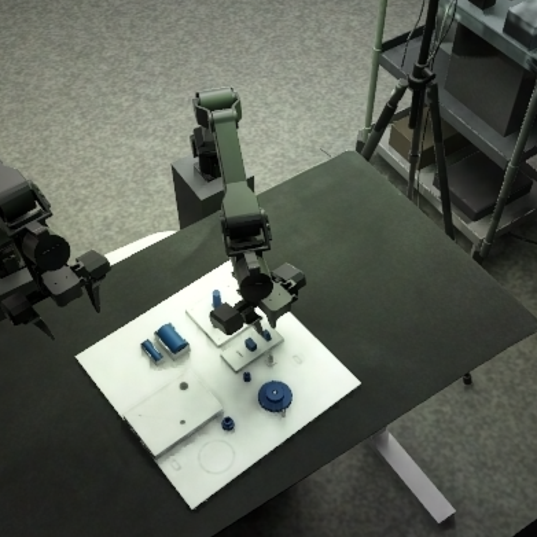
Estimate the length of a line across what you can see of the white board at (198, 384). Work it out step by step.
True size ≈ 38.4 cm
Edges: (133, 433), (292, 315)
Size in pixels = √((292 - 133)² + (433 - 315)²) = 198 px
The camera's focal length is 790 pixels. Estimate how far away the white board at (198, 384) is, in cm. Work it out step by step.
Depth = focal length · true size / size in pixels = 790 · 38.4 / 198 = 153.2 cm
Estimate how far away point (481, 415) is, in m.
2.345
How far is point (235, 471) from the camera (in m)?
1.355
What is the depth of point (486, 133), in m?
2.418
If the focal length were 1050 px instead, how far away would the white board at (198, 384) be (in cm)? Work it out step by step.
Depth = focal length · true size / size in pixels = 1050 · 38.4 / 198 = 203.6 cm
